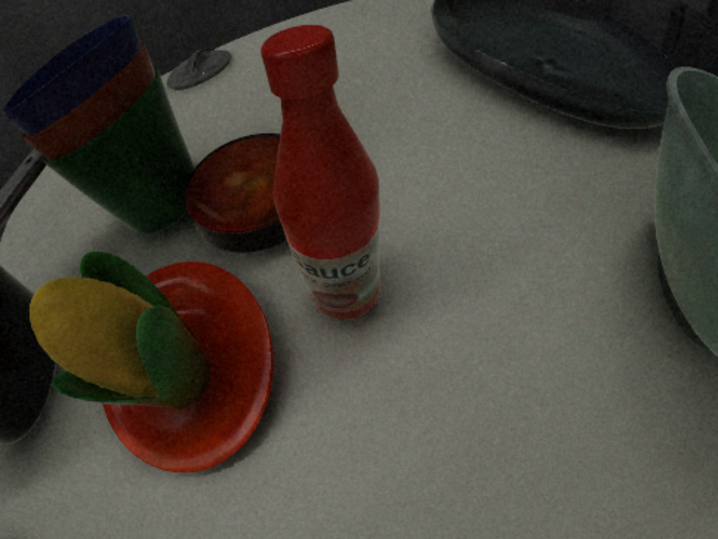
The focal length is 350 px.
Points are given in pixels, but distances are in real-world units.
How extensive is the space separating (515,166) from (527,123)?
0.049m

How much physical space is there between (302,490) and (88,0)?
2.374 feet

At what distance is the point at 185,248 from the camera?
179mm

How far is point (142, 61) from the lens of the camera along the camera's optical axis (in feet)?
0.390

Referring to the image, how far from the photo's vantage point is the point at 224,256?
6.82 inches

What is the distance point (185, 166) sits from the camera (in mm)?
177

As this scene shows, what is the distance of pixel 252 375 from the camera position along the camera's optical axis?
0.130 metres

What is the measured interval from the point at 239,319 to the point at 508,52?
1.021 ft

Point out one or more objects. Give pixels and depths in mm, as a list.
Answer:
- gray round lid (212,61): 289 mm
- red sauce bottle (336,208): 90 mm
- blue cup (86,71): 92 mm
- dark gray plate (621,67): 248 mm

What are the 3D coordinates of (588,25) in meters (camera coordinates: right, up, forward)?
(0.275, 0.286, 0.279)

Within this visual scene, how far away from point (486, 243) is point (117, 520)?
22.6 centimetres

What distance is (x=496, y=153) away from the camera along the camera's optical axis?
0.634 ft

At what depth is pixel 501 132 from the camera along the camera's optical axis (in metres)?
0.203

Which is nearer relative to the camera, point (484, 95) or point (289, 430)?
point (289, 430)

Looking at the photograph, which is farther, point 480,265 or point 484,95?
point 484,95

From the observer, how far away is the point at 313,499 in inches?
4.46

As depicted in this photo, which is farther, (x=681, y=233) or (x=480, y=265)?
(x=480, y=265)

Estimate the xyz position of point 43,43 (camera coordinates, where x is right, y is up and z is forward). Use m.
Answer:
(-0.536, 0.391, 0.329)
